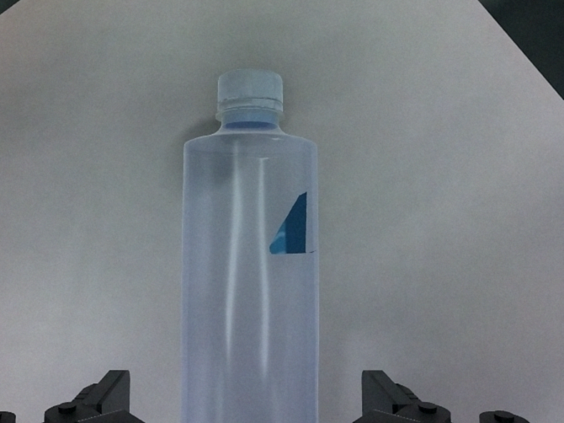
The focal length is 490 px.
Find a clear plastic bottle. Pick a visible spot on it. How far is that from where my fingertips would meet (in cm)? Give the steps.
Where the fingertips would meet: pixel (245, 392), depth ≈ 18.7 cm
Clear plastic bottle: pixel (230, 362), depth ≈ 19.3 cm
Forward = object depth − fingertip depth = 19.3 − 18.7 = 0.6 cm
Right of the fingertips ≈ -0.6 cm
Down from the fingertips ≈ -0.9 cm
Distance = √(forward² + right² + down²) = √(0.6² + (-0.6)² + (-0.9)²) = 1.2 cm
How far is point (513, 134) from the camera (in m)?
0.262
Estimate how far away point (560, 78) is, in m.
1.028
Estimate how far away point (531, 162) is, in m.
0.260
